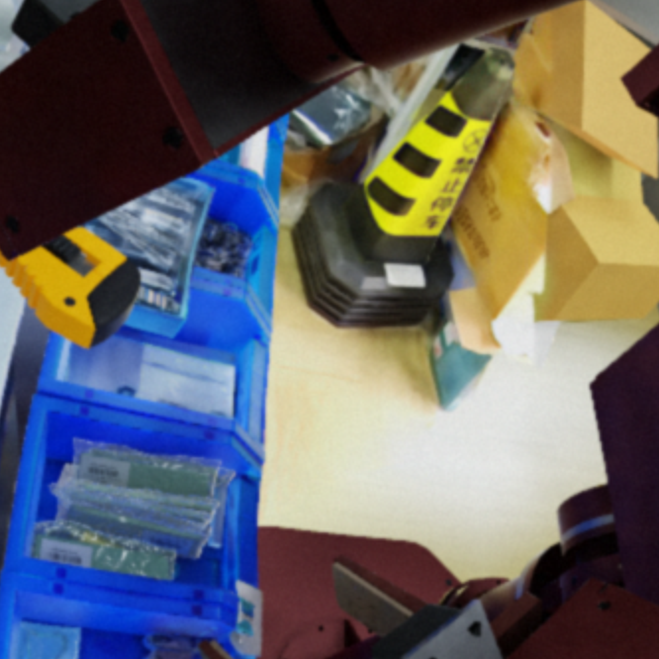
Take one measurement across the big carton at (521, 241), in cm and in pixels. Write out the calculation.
True size: about 50.6 cm
Edges: (455, 203), (646, 314)
Apparent size = sqrt((646 - 455)^2 + (314 - 203)^2) = 221 px
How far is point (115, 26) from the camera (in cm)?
14.2
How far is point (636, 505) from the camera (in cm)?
51.9
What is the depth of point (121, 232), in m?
0.53
